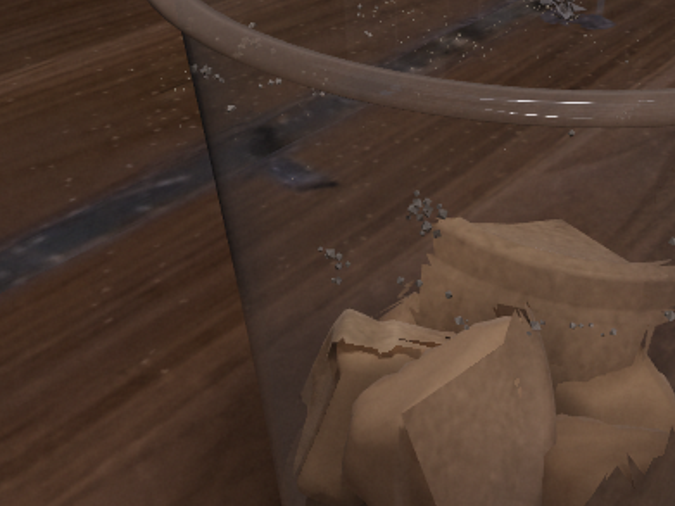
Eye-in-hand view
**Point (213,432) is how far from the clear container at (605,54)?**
4.6 inches.

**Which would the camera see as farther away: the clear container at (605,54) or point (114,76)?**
Point (114,76).

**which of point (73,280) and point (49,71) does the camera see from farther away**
Point (49,71).

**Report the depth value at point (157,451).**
8.8 inches.

